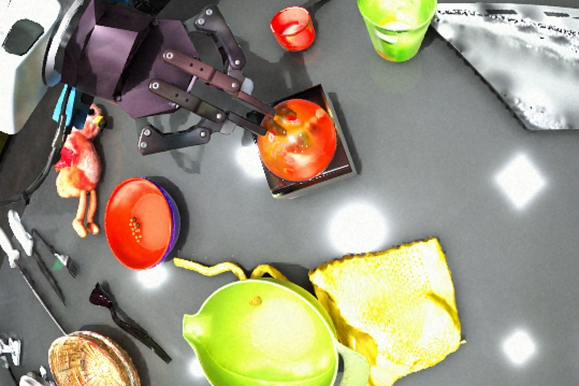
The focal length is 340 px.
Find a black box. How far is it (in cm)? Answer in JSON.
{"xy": [287, 146], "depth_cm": 33.7}
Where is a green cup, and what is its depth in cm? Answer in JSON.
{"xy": [401, 28], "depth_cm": 41.6}
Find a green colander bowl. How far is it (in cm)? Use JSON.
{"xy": [280, 362], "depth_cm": 46.8}
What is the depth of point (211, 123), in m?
0.259
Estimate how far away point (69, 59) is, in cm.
17.4
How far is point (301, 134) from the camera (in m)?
0.334
